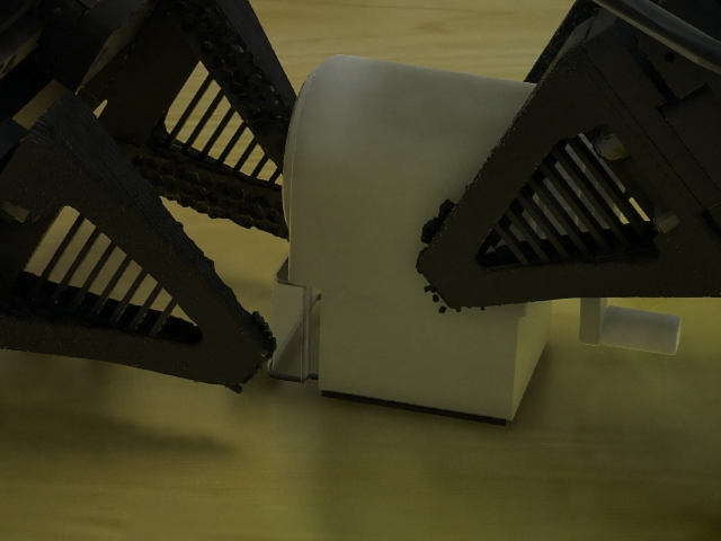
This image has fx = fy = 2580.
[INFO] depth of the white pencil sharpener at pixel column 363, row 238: 61.5 cm
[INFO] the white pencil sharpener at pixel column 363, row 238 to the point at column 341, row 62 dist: 4.4 cm
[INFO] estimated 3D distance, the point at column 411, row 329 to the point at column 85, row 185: 9.2 cm
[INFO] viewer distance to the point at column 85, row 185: 58.0 cm
